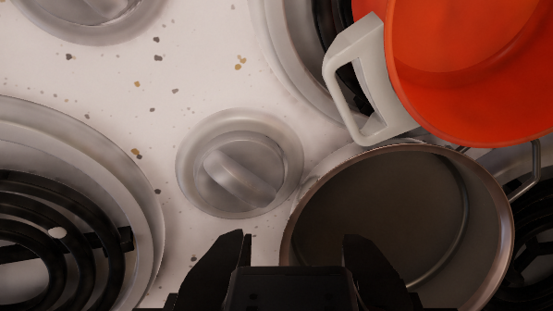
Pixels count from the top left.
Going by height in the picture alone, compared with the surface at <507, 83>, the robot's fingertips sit lower.
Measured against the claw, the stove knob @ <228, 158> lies left.
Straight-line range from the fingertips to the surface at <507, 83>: 101 mm.
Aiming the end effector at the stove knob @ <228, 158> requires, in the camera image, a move up.
